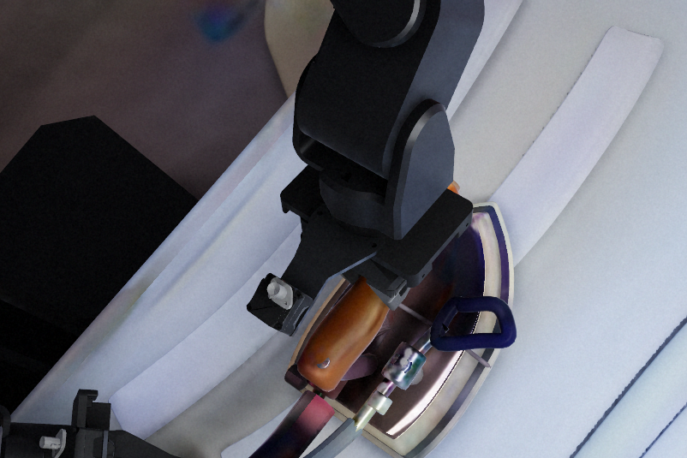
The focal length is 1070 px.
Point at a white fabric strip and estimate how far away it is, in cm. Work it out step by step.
Position in the image: (660, 405)
Endpoints: (631, 385), (673, 420)
Span in the image = sqrt((673 - 631)**2 + (420 - 385)**2) = 55 px
Real span ~ 3.6 cm
Distance from the camera = focal length * real span / span in the image = 1070 * 3.6 / 55 = 70.0 cm
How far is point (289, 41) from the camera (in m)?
1.764
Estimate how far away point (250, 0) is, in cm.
186.0
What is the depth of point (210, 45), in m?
1.856
